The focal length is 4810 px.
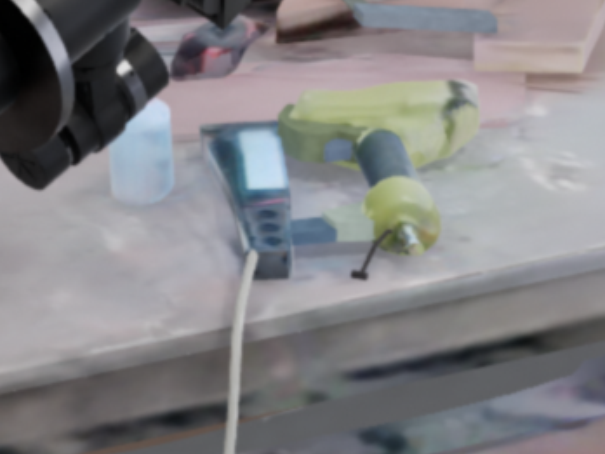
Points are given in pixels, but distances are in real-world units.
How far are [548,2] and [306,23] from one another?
0.829 feet

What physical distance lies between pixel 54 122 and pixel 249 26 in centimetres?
106.7

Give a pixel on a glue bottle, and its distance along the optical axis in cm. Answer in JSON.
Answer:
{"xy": [152, 162], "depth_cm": 431.8}

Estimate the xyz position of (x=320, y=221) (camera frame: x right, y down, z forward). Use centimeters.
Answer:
(1.6, -0.5, 424.0)

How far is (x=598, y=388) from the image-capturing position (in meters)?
4.46

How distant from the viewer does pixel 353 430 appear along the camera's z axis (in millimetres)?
4362

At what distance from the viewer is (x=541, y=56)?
461.9 cm

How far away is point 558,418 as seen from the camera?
4.44m

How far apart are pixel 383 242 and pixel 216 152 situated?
0.22m

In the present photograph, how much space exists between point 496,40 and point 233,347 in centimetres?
67.5

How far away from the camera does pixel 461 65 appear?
15.288 ft

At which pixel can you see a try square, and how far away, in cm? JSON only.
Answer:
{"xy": [451, 23], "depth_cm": 462.5}

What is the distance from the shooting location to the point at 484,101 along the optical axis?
4.58 meters

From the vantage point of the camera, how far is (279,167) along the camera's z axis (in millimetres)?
4346

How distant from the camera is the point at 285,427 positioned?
4336 mm

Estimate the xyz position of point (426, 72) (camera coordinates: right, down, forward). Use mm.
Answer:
(120, -149, 4640)
